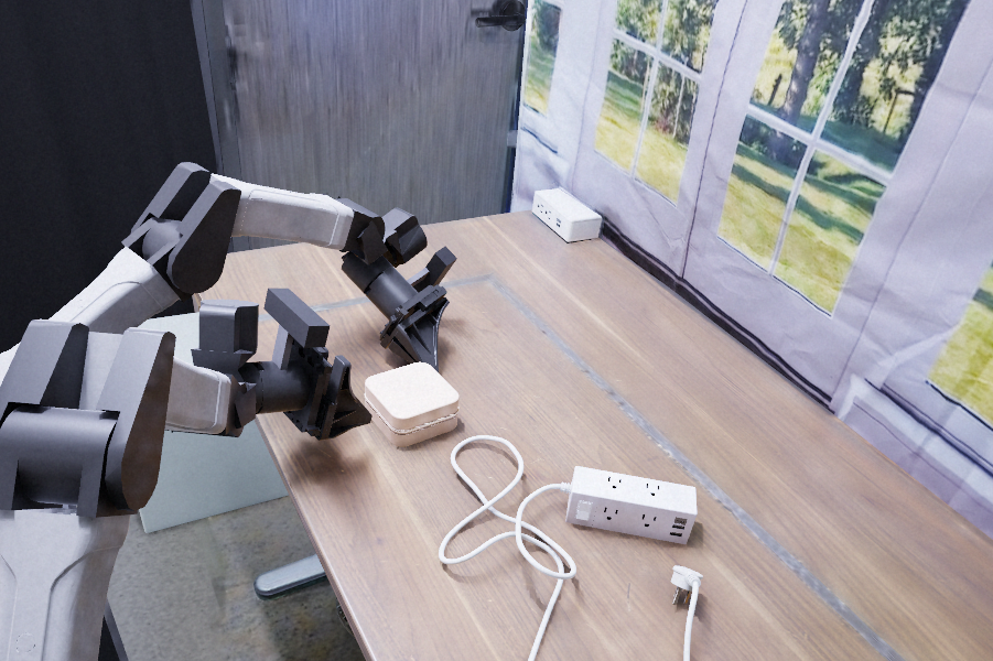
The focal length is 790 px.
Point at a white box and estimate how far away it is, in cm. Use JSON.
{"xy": [572, 212], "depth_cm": 148.0}
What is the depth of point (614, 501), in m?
0.883
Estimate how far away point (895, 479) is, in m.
1.028
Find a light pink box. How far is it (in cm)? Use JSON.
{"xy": [408, 401], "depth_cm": 98.8}
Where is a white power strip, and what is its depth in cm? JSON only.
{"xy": [625, 505], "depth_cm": 88.3}
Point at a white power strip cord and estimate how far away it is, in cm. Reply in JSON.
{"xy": [686, 574], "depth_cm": 81.7}
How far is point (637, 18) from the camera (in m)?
1.243
